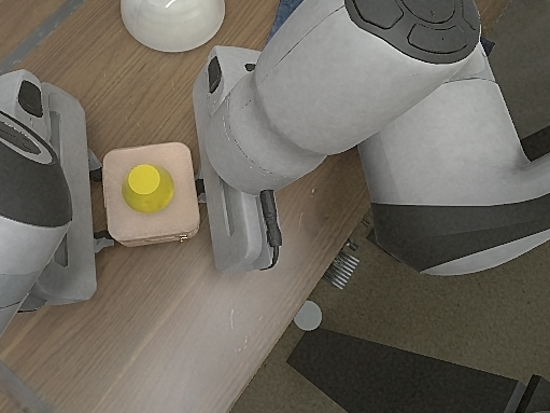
Seen from the camera, the yellow cup at 150,180 lies at a depth of 34.8cm.
Taking the pink box at 183,223 as the reference, the point at 524,1 is farther away by 68.3cm.
Seen from the camera, the point at 432,175 lies at a depth of 24.0cm.
Between the point at 263,412 and the point at 245,352, the more distant from the lens is the point at 263,412.
